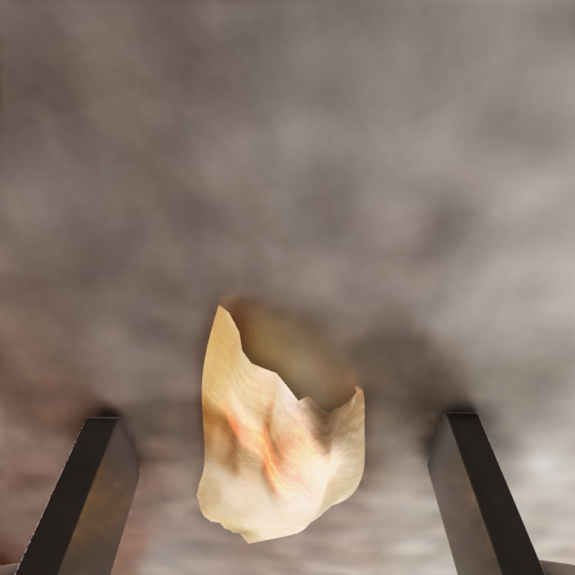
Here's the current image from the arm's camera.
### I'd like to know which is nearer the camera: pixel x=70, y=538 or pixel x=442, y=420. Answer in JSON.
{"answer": "pixel x=70, y=538"}

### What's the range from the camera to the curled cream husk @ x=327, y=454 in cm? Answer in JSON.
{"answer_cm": 9}

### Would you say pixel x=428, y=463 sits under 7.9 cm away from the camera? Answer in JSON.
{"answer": false}

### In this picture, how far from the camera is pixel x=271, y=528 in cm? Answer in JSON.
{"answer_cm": 10}

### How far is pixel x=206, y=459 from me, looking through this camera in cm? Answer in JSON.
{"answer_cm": 10}

